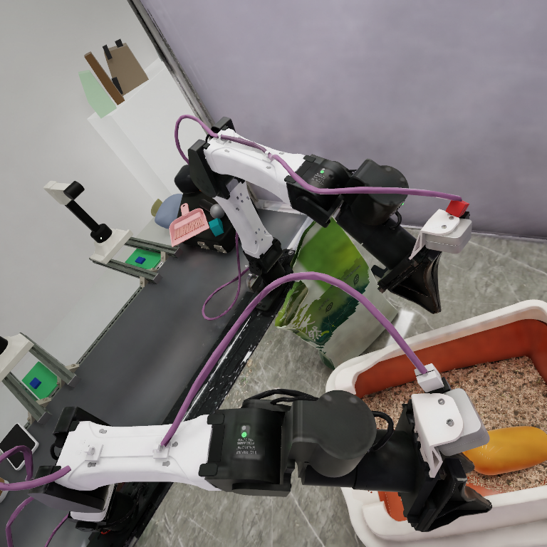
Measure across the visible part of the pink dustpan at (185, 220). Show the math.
Actual size ≈ 12.9 cm
Endpoints: (169, 229), (203, 212)
Size in the image = √((203 - 169)² + (229 - 212)²) = 38 px
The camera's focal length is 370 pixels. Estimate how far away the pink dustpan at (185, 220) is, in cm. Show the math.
Distance = focal length × actual size / size in the image = 370 × 12.9 / 38 = 125.6 cm
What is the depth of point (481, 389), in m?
0.630
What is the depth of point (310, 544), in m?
0.609
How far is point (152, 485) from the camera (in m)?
0.763
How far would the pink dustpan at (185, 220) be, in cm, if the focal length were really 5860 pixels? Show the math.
Distance = focal length × actual size / size in the image = 5860 × 12.9 / 38 = 1989.3 cm
